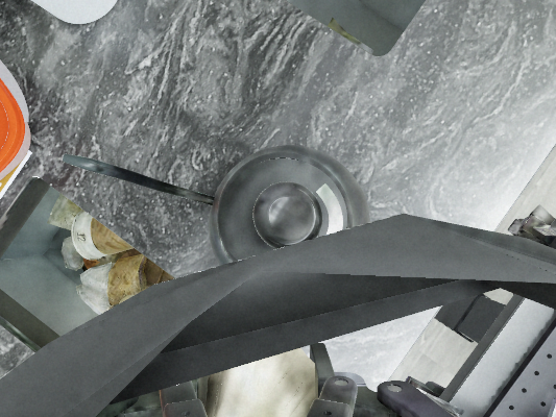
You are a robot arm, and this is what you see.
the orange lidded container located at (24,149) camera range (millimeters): 400
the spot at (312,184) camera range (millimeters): 239
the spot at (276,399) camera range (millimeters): 165
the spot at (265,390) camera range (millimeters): 164
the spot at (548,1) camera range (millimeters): 405
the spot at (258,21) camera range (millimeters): 417
